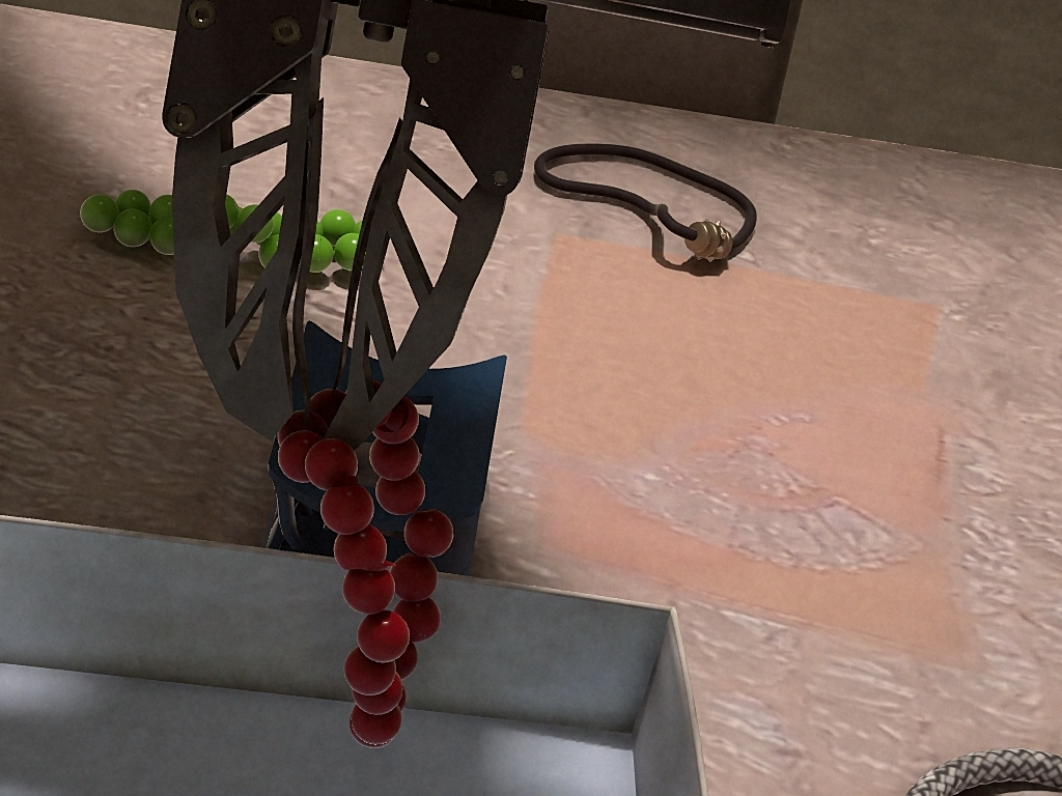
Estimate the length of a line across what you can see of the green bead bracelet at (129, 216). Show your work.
Actual size ≈ 1.5 cm
Edges: (125, 245), (133, 189)
Size in the image = √((133 − 125)² + (245 − 189)²) = 57 px
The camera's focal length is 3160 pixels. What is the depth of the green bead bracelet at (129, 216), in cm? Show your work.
Distance from the camera = focal length × actual size ÷ size in the image = 3160 × 1.5 ÷ 57 = 83.2 cm
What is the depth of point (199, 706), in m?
0.665
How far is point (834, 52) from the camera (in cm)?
219.1
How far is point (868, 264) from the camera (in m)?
0.874
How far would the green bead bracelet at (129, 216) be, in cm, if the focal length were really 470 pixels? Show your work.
Distance from the camera = focal length × actual size ÷ size in the image = 470 × 1.5 ÷ 57 = 12.4 cm
